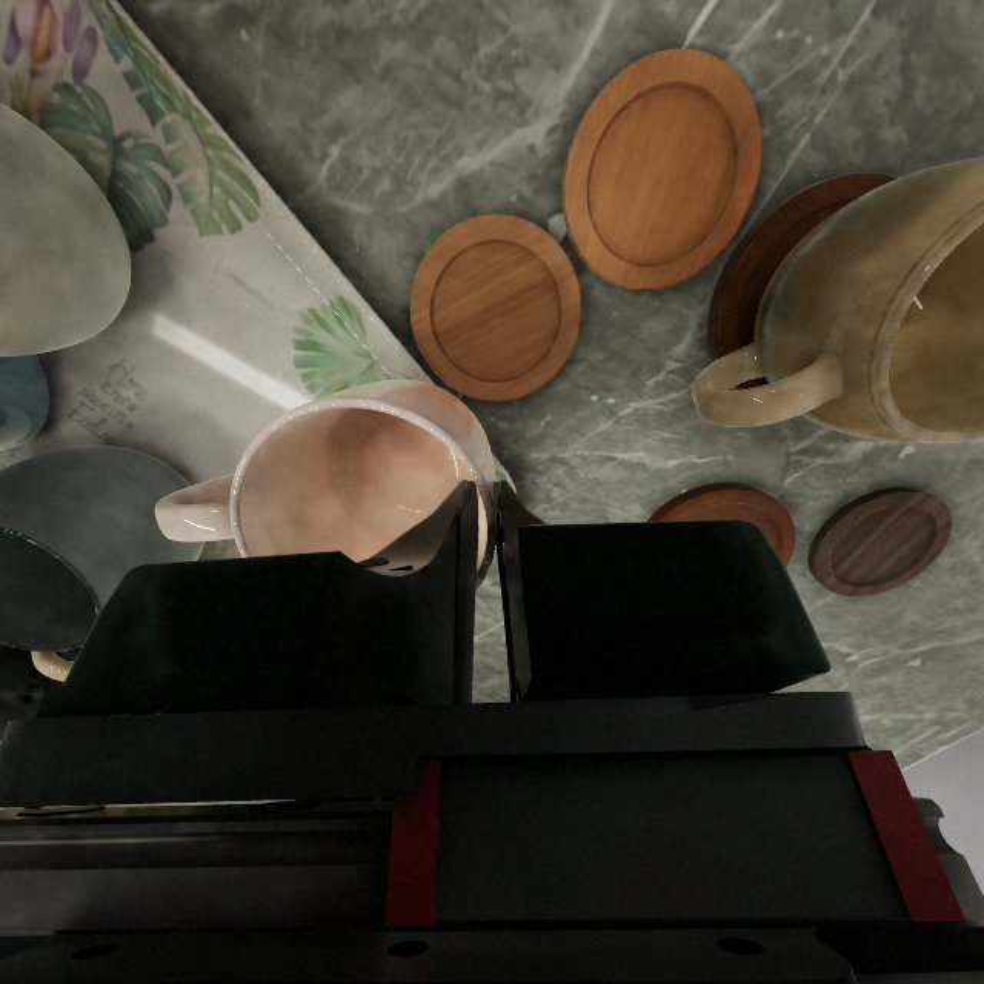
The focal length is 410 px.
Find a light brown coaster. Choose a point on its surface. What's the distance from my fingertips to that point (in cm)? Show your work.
Where the fingertips would meet: at (485, 471), depth ≈ 14.3 cm
Light brown coaster: at (515, 292), depth ≈ 21.5 cm
Ahead = object depth − fingertip depth = 21.5 − 14.3 = 7.2 cm
Right of the fingertips ≈ 1.5 cm
Down from the fingertips ≈ -9.7 cm
Distance = √(ahead² + right² + down²) = √(7.2² + 1.5² + (-9.7)²) = 12.2 cm
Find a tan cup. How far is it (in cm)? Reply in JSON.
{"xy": [912, 275], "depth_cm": 13.2}
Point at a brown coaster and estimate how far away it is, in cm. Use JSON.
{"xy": [884, 546], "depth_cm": 29.3}
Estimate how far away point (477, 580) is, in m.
0.142
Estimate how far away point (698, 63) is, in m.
0.173
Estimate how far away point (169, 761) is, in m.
0.027
